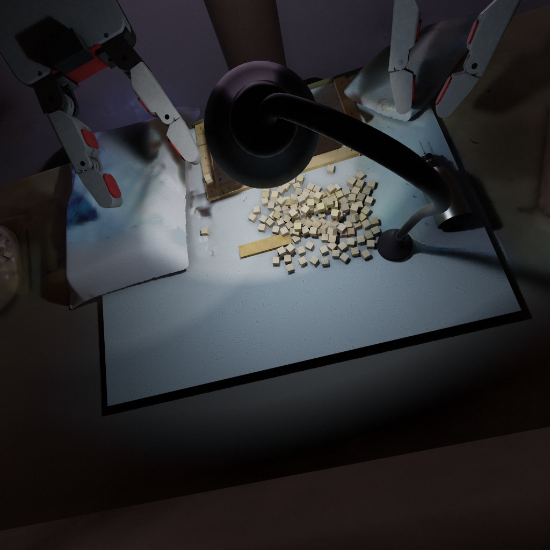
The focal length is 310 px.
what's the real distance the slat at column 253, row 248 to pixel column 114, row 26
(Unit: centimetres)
31.0cm

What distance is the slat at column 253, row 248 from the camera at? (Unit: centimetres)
47.1cm

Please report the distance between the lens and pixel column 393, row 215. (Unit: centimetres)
45.3cm

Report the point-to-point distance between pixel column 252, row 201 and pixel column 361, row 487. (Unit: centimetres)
66.9cm

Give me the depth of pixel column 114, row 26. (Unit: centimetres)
35.8cm

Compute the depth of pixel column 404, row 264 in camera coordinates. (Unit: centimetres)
43.2cm

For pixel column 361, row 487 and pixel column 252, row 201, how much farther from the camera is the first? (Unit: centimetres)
19.9cm

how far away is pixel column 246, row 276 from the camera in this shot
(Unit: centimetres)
47.0cm

